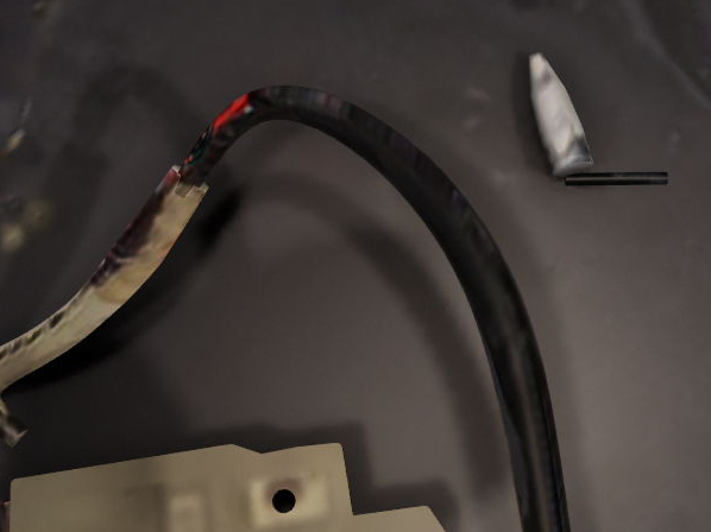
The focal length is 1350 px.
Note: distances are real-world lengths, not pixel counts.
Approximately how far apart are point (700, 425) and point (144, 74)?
0.359 feet

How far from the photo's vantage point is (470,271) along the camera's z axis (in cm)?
16.4

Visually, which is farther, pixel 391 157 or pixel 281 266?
pixel 281 266

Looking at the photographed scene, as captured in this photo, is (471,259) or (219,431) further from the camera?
(219,431)

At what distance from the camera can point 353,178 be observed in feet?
0.740

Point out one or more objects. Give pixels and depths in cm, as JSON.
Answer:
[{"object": "small white nozzle", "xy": [546, 94], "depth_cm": 22.0}]

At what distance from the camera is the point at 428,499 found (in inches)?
8.44

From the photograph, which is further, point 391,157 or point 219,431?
point 219,431

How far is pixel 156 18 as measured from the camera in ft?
0.766

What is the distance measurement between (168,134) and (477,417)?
7.0cm

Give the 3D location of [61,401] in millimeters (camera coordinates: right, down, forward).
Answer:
(-47, 22, 221)

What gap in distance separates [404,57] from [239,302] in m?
0.050

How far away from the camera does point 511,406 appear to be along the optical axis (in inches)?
6.24

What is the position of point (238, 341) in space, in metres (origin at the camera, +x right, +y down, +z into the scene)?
(-0.019, 0.012, 0.221)

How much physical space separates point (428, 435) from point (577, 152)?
2.02 inches

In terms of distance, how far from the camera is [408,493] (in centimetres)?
21.5

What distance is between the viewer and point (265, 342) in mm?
221

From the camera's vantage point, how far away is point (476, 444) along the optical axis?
0.708 feet
